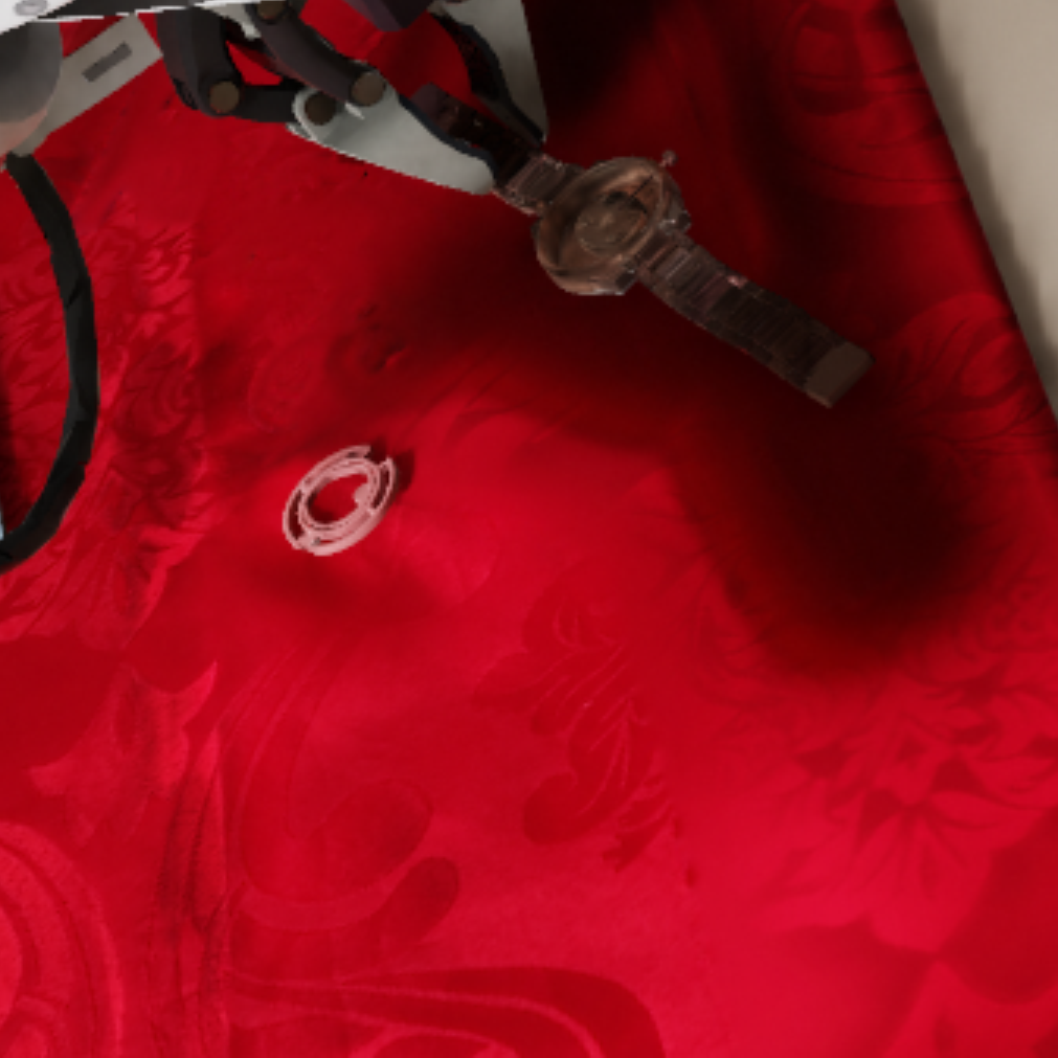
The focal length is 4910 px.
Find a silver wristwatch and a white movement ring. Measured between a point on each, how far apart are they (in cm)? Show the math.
Silver wristwatch: pixel (670, 274), depth ≈ 113.0 cm
White movement ring: pixel (340, 529), depth ≈ 113.7 cm
Difference in the image plane ≈ 9.6 cm
Depth difference = 113.7 - 113.0 = 0.7 cm
Distance = √(difference in the image plane² + depth difference²) = √(9.6² + 0.7²) = 9.6 cm
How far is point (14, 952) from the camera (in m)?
1.109
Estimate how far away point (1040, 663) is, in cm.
99.6
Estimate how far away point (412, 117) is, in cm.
115.4
